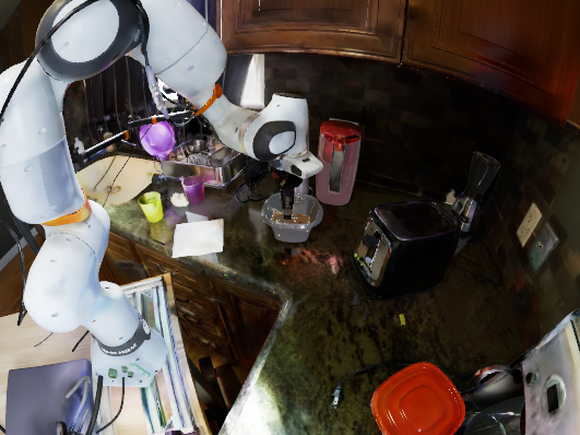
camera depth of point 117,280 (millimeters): 1210
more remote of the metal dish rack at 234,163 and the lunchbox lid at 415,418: metal dish rack
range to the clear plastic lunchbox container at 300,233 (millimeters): 722
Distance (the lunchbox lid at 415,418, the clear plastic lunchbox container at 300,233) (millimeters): 536
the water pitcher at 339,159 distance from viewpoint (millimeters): 738
